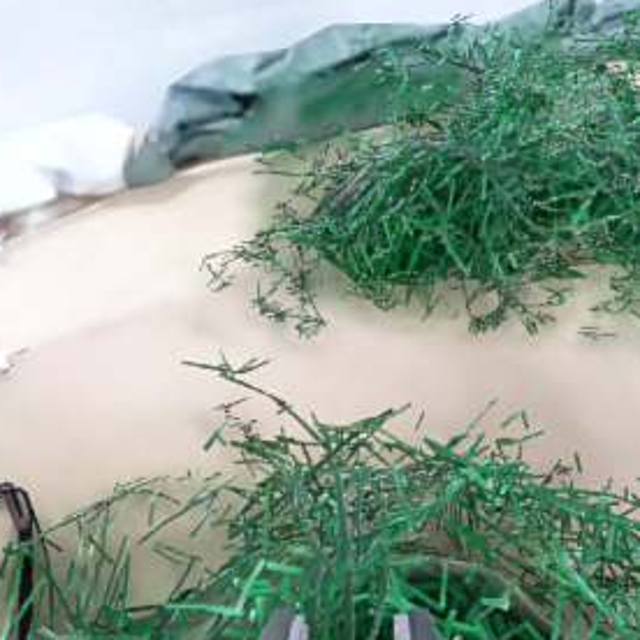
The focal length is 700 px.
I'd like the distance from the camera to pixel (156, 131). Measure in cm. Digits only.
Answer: 55
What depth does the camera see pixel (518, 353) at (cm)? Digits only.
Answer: 42
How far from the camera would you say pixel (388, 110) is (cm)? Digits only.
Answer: 62
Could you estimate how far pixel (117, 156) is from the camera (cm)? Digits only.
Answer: 56
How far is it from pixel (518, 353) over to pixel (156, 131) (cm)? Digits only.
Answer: 32
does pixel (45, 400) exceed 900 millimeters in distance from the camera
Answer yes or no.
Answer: No
